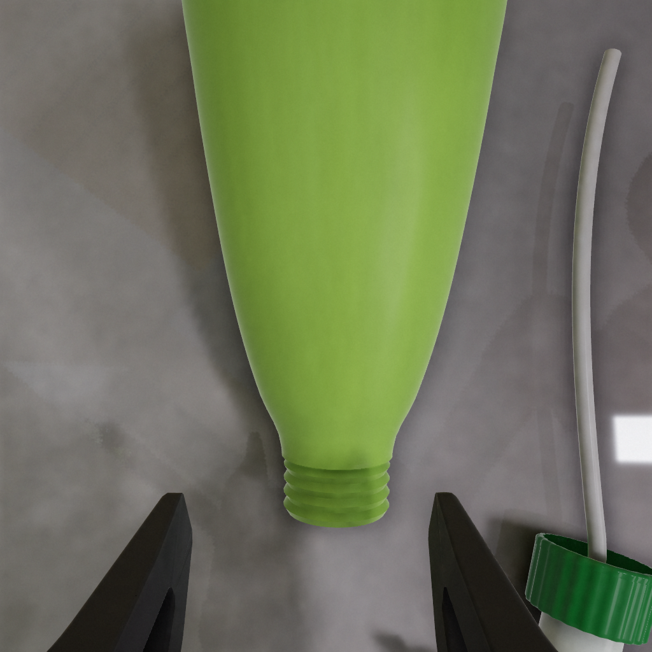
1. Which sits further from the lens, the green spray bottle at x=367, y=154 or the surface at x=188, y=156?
surface at x=188, y=156
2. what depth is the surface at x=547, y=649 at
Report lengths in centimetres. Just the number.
7.6
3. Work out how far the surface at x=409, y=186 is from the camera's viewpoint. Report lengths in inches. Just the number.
4.6
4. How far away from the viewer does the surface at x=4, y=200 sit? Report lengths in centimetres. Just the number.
17.3
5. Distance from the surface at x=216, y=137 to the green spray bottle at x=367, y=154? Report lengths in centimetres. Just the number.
3.2
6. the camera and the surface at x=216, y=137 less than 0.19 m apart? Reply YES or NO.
YES
